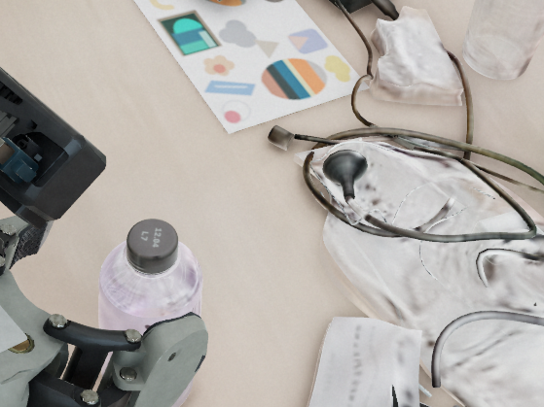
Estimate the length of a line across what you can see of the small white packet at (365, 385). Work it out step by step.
True size ~ 7.7 cm
Opposite edges: (314, 376), (419, 395)
Apparent size = sqrt((419 - 314)**2 + (395 - 376)**2) = 107 px
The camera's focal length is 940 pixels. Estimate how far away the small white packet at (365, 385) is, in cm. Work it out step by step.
Depth = focal length * true size / apparent size = 940 * 7.7 / 107 = 67.6 cm
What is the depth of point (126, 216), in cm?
76.5
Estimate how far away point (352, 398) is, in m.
0.672
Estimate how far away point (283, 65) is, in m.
0.912
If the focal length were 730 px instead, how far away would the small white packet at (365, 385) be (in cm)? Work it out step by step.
Depth = focal length * true size / apparent size = 730 * 7.7 / 107 = 52.5 cm
